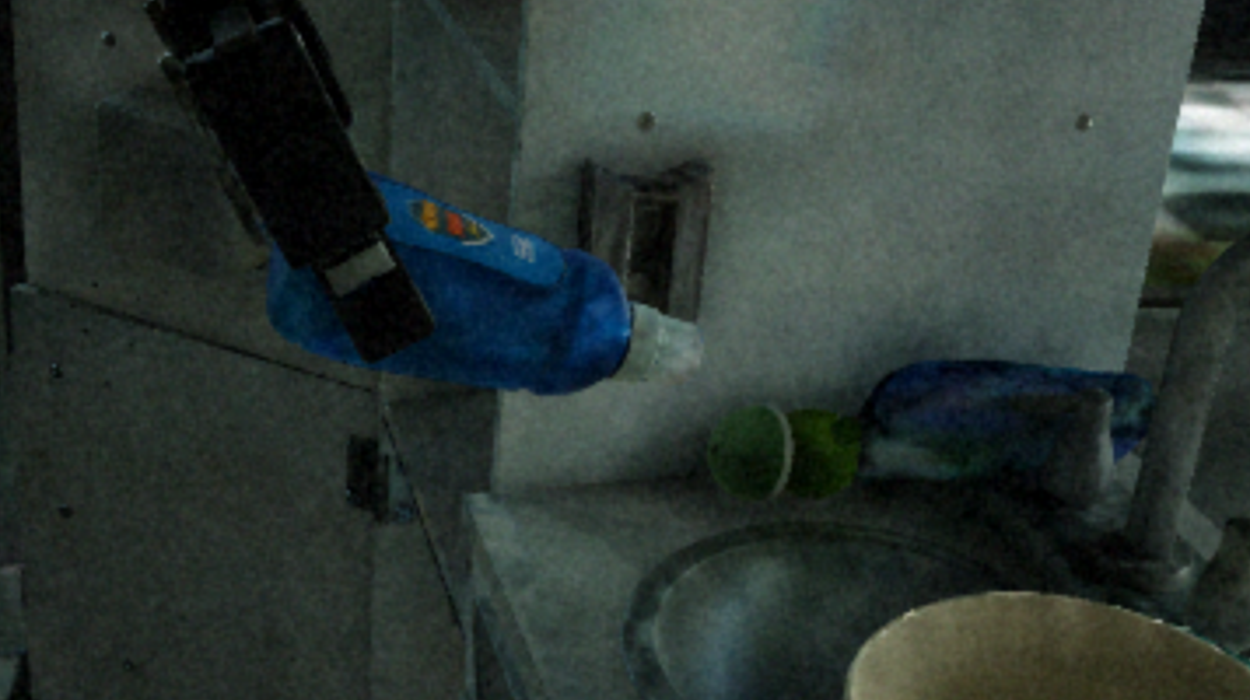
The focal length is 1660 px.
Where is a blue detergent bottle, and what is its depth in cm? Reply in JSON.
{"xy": [526, 295], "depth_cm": 47.5}
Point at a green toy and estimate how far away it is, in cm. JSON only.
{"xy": [744, 463], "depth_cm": 64.8}
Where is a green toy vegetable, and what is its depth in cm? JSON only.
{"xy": [828, 470], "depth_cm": 66.2}
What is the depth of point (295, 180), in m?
0.398
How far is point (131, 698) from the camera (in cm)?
104.9
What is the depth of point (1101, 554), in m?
0.624
